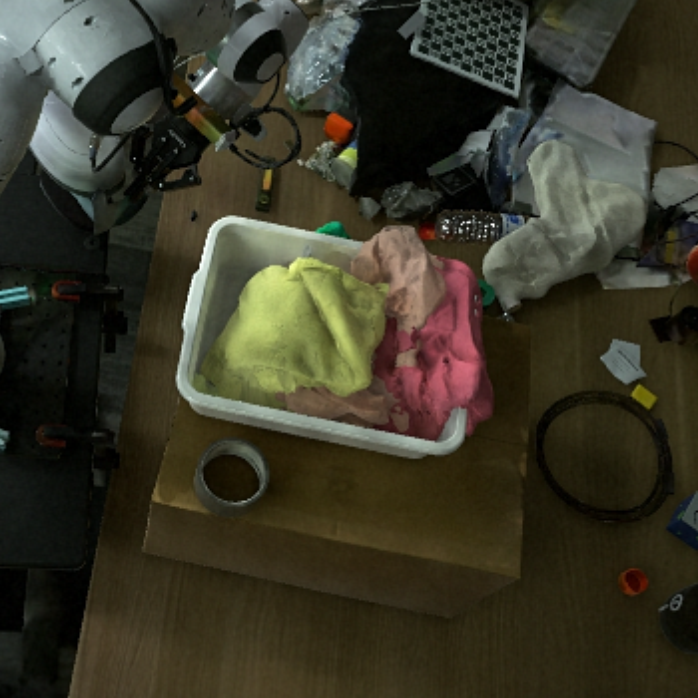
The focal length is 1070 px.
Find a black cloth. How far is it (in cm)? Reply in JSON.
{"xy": [407, 134], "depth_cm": 182.3}
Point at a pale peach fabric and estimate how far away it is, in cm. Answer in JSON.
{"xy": [399, 252], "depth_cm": 137.8}
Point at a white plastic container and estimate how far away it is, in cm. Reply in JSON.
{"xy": [246, 256], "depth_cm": 144.4}
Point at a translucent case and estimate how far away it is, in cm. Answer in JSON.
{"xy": [581, 18], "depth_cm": 199.2}
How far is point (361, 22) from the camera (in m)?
1.891
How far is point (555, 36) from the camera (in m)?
1.961
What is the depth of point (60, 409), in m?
1.529
